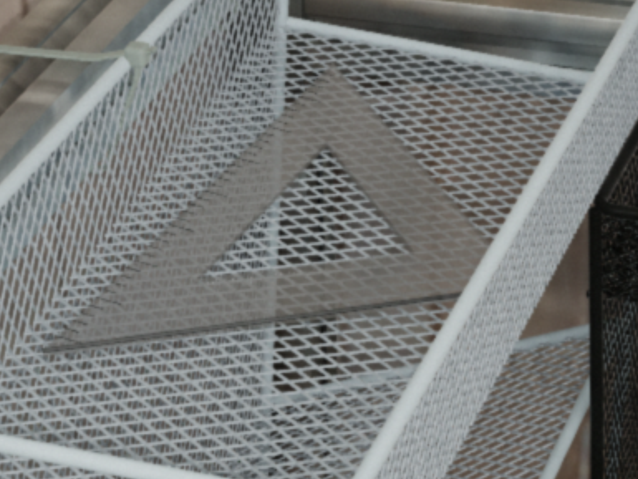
Input: is pixel (623, 390) further away than 40cm from cam
Return a boolean.
Output: True
Input: Give me the range from the camera to pixel (627, 2). I need it in cm. Just the number.
Output: 87.8
Input: Give me the range from the camera to the clear set square @ (158, 275). I need it in cm. Just the number.
Output: 70.4
